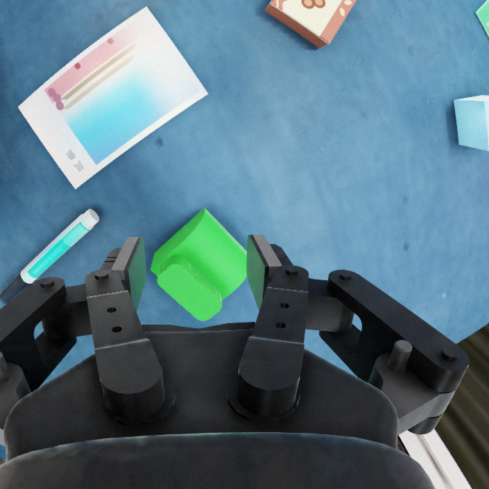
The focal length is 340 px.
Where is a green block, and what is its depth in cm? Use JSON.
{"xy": [192, 277], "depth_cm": 26.0}
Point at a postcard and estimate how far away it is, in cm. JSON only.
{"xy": [138, 64], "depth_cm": 26.1}
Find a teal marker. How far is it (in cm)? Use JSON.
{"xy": [71, 238], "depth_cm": 29.1}
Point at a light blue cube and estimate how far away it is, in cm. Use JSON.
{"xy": [474, 121], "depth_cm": 24.5}
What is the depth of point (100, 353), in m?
0.064
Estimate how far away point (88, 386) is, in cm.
6.5
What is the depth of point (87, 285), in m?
0.107
